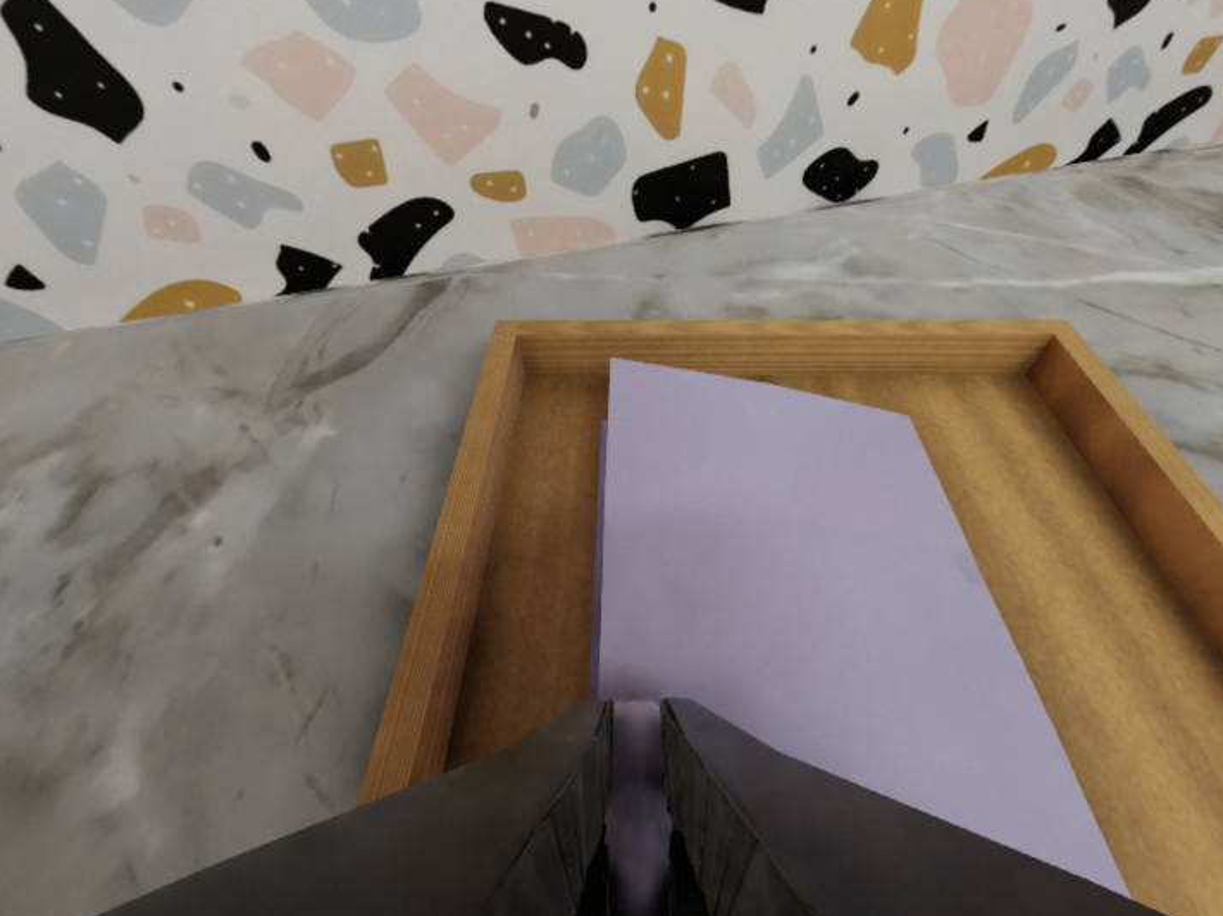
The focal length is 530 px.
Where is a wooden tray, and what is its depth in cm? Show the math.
Location: (898, 357)
Edges: (520, 348), (1043, 346)
Span in pixels = √((1043 − 520)² + (348 − 346)²) = 523 px
Real span ≈ 17.3 cm
Depth = focal length × real span ÷ span in pixels = 530 × 17.3 ÷ 523 = 17.5 cm
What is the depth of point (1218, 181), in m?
0.298
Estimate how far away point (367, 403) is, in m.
0.190
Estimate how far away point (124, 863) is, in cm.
10.7
